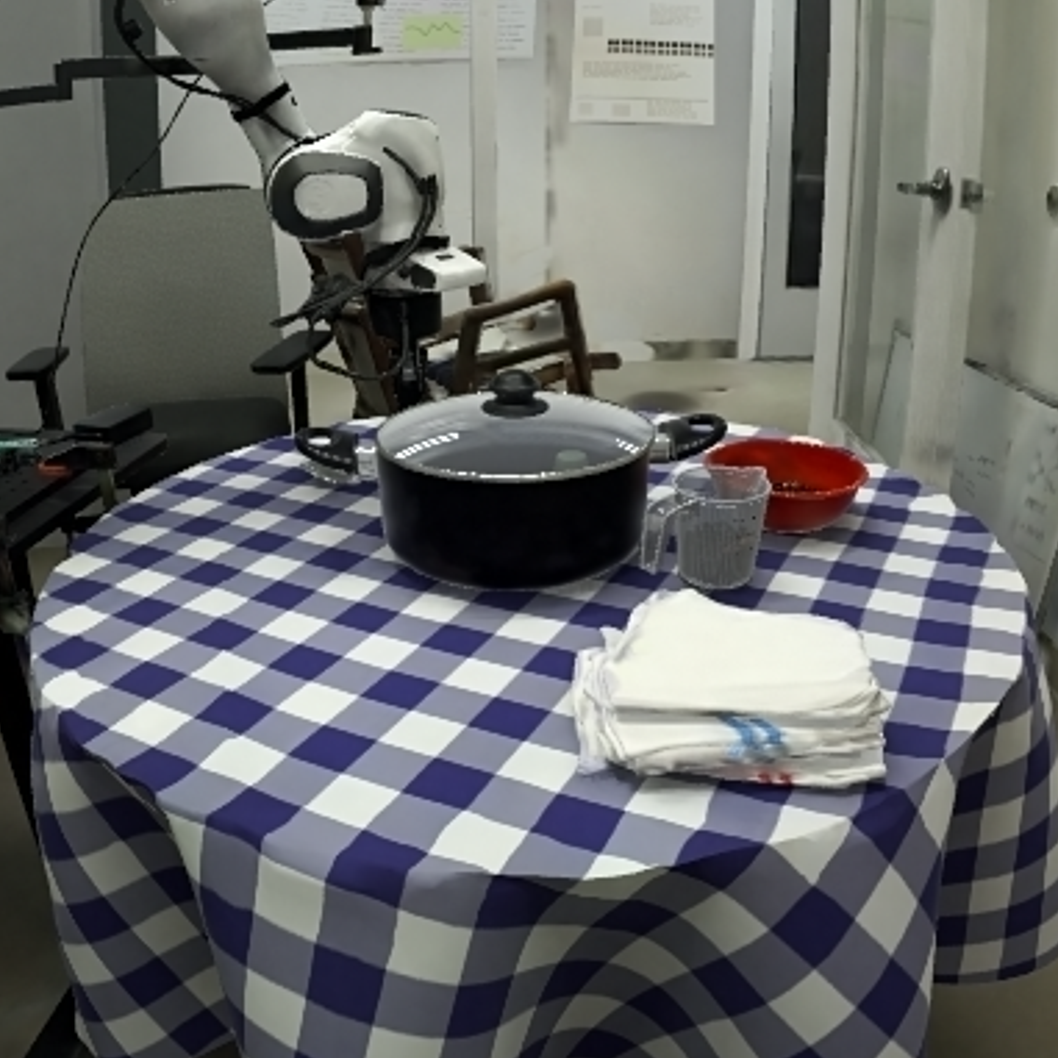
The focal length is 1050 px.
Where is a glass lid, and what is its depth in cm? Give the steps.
Position in the image: (531, 431)
Edges: (380, 426), (651, 426)
Size in pixels = 651 − 380 = 271 px
Actual size ≈ 24.4 cm
Depth = focal length × actual size ÷ size in pixels = 1050 × 24.4 ÷ 271 = 94.5 cm
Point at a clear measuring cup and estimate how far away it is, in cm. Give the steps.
Position in the image: (731, 537)
Edges: (644, 509), (760, 534)
Size in pixels = √((760 − 644)² + (534 − 509)²) = 119 px
Actual size ≈ 10.1 cm
Depth = focal length × actual size ÷ size in pixels = 1050 × 10.1 ÷ 119 = 89.1 cm
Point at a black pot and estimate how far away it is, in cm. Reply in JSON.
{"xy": [537, 526], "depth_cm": 83.2}
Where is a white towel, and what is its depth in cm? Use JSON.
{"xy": [659, 745], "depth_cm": 61.4}
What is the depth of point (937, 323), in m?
1.976
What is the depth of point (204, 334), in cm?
216.7
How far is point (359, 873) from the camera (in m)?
0.549
